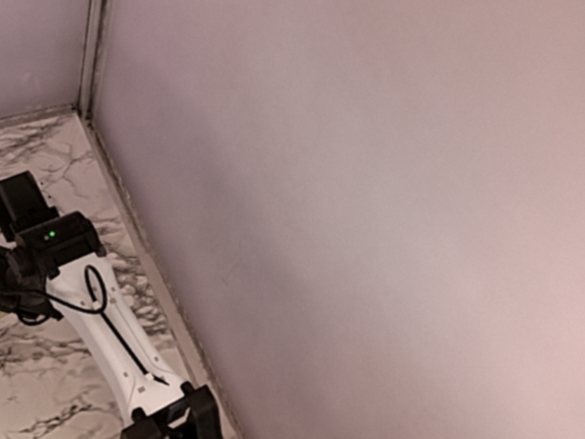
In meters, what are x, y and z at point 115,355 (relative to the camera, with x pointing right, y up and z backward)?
(-0.169, -0.130, -0.835)

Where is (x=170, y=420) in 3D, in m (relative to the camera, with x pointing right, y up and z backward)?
(-0.119, -0.195, -0.847)

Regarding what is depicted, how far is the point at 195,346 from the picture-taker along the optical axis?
4.631 feet

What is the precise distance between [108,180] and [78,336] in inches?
12.14

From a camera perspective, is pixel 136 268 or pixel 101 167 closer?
pixel 136 268

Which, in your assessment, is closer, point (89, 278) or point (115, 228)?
point (89, 278)

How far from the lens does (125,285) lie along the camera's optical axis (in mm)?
1379

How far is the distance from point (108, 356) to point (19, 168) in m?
0.685

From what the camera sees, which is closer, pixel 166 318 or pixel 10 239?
pixel 10 239

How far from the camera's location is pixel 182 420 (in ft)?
4.257

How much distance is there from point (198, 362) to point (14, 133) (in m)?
0.488

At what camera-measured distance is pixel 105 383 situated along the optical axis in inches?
50.92

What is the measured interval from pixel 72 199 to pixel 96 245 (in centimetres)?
56.2

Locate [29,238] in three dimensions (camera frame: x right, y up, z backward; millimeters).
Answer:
(-263, -19, -880)

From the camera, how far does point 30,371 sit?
127.3 centimetres

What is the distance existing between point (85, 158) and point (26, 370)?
380 millimetres

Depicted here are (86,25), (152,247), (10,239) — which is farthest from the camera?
(152,247)

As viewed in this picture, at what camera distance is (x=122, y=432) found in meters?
0.794

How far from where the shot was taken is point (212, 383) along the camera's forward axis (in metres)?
1.379

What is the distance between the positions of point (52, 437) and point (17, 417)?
0.056 meters

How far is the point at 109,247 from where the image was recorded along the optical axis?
4.602 feet

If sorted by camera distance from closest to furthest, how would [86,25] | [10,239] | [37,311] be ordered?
1. [10,239]
2. [37,311]
3. [86,25]

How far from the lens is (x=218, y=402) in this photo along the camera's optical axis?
1.366 meters
